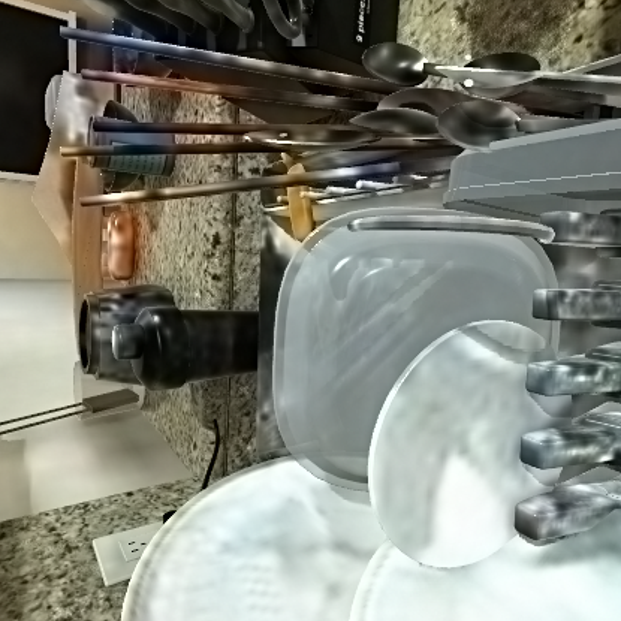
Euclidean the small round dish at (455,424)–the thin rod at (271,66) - 20.8 centimeters
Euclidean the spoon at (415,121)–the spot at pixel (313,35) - 27.6 centimeters
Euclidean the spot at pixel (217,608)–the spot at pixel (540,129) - 30.2 centimeters
